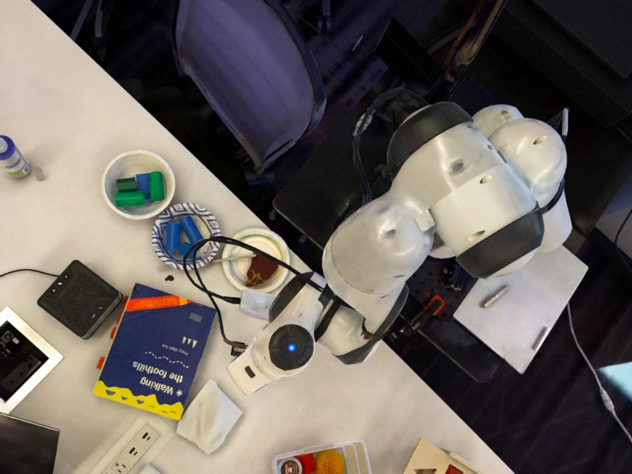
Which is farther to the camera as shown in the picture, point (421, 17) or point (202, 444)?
point (421, 17)

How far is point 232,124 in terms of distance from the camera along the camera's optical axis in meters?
1.64

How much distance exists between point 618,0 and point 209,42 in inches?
38.08

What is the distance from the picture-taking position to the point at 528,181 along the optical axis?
2.450 ft

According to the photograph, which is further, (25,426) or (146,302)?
(146,302)

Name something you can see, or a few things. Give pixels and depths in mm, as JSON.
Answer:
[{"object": "blue book", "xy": [140, 352], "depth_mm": 1318}, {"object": "white tissue", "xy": [211, 429], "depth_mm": 1312}]

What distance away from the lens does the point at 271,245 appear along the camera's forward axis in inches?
57.52

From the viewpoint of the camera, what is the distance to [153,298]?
1.34 meters

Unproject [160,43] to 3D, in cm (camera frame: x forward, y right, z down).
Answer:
(230.9, -56.7, -70.4)

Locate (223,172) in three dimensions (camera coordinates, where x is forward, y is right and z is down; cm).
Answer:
(182.4, -26.5, -18.5)

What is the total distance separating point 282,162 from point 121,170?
0.95 metres

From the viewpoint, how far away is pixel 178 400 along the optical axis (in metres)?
1.31

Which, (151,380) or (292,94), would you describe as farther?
(292,94)

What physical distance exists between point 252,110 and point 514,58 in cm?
64.3

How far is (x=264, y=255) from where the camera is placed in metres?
1.00

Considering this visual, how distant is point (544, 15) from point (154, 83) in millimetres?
1373

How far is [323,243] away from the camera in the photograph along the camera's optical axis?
4.397ft

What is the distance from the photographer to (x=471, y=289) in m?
1.37
